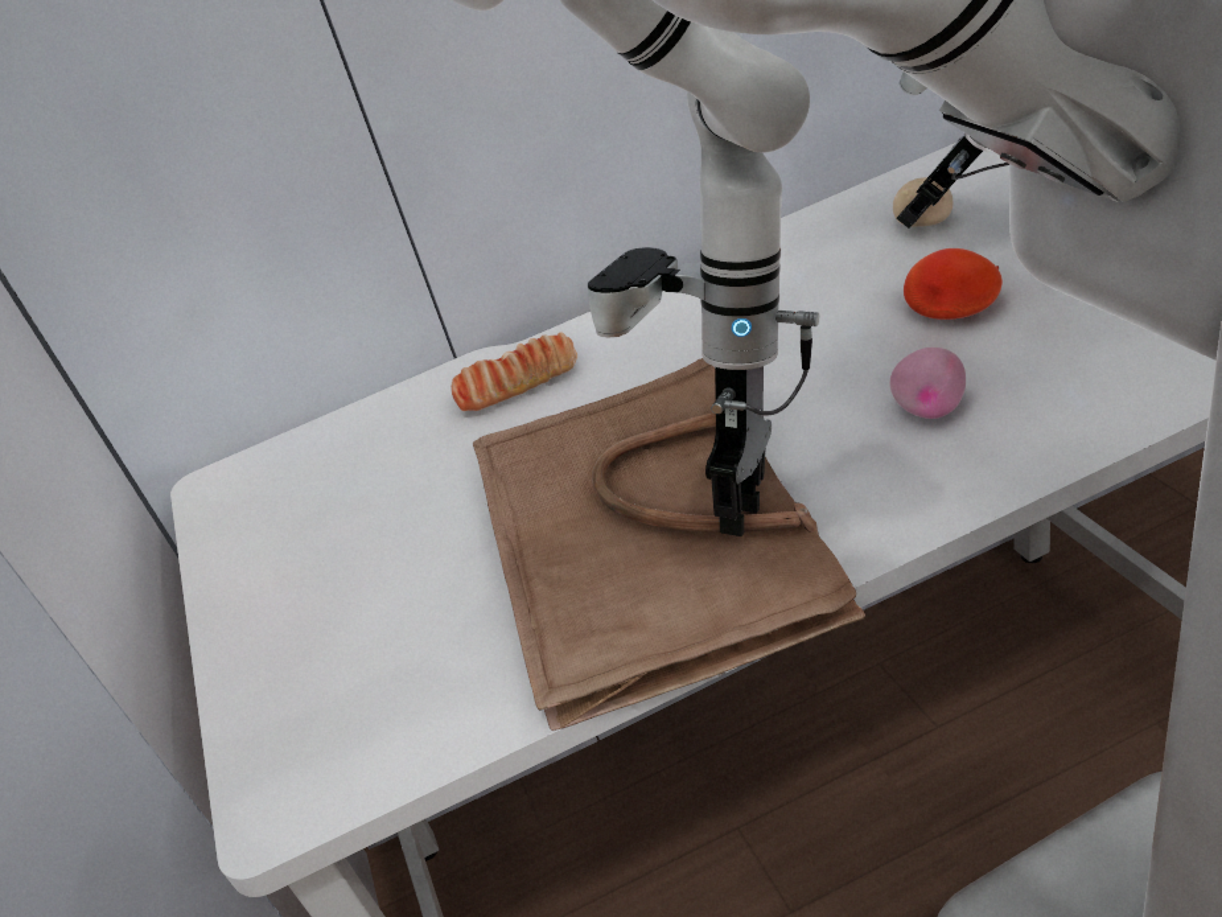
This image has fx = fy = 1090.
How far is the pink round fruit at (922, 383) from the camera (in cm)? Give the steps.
Real span ≈ 6.5 cm
Opposite edges: (889, 383), (965, 383)
Span in the image = 965 − 889 = 76 px
Distance from the camera = focal length × real span / span in the image = 1090 × 6.5 / 76 = 93.2 cm
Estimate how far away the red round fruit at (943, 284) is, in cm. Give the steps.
Real span ≈ 9.4 cm
Opposite edges: (903, 284), (1002, 284)
Span in the image = 1002 − 903 = 99 px
Distance from the camera = focal length × real span / span in the image = 1090 × 9.4 / 99 = 103.5 cm
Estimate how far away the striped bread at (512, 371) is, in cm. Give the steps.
Real span ≈ 14.4 cm
Opposite edges: (453, 397), (573, 346)
Span in the image = √((573 − 453)² + (397 − 346)²) = 130 px
Distance from the camera = focal length × real span / span in the image = 1090 × 14.4 / 130 = 120.7 cm
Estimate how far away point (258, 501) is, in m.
1.187
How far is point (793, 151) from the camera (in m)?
1.330
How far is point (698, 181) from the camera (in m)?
1.305
